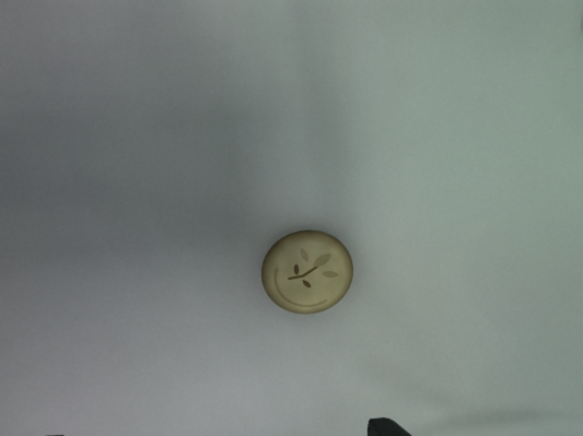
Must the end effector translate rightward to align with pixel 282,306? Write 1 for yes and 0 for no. 1
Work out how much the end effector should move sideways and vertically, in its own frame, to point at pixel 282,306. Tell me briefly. It's 1.9 centimetres right and 4.3 centimetres down.
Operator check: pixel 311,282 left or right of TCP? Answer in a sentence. To bring the tool in line with pixel 311,282, nudge it right.
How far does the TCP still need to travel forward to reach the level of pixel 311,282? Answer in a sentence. Depth-wise, along the approach, pixel 311,282 lies in front of the fingers by 10.8 centimetres.
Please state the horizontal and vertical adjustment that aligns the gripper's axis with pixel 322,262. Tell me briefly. It's 2.9 centimetres right and 2.9 centimetres down.
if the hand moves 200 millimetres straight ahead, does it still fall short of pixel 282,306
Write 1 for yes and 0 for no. 0
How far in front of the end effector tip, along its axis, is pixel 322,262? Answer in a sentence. Along where the gripper points, the separation between its tips and pixel 322,262 is 10.9 centimetres.
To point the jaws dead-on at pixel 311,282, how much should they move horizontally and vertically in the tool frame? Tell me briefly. The gripper should go 2.6 centimetres right and 3.5 centimetres down.
